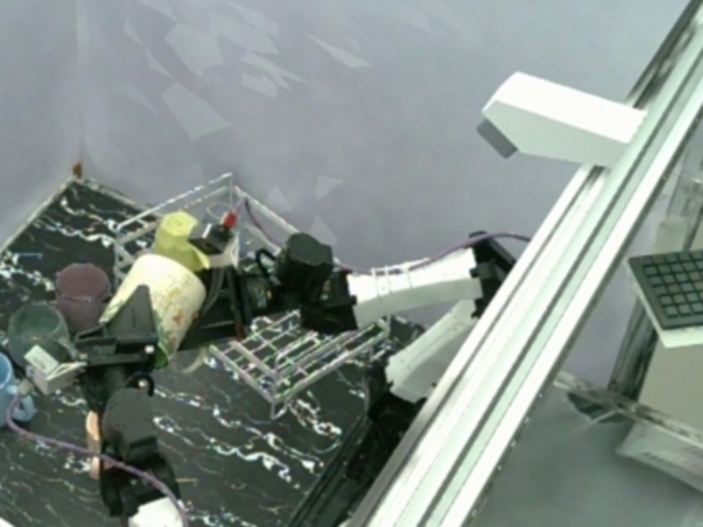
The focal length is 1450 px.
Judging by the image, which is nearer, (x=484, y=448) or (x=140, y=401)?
(x=484, y=448)

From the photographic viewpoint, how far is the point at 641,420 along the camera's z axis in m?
2.364

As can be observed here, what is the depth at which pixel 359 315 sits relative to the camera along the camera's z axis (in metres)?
2.010

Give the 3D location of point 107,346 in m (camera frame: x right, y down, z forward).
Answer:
(-0.302, 0.103, 1.788)

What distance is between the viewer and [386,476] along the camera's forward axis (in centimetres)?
105.6

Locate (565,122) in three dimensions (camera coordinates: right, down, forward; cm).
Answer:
(19.0, -12.5, 130.4)

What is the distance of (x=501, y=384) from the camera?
3.515 feet

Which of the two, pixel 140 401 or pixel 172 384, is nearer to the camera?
pixel 140 401

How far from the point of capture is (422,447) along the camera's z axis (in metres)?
1.089

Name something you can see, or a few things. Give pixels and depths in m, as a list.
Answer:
- white wire dish rack (283, 396): 2.242 m

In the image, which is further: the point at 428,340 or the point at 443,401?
the point at 428,340

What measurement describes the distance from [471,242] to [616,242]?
819 millimetres

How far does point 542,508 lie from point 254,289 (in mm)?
605

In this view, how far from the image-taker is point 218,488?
2.191m

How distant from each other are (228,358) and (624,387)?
2.138 ft

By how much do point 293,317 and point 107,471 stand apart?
815mm

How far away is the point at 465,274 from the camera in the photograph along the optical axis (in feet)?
6.511

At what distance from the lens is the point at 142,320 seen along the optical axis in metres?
1.741
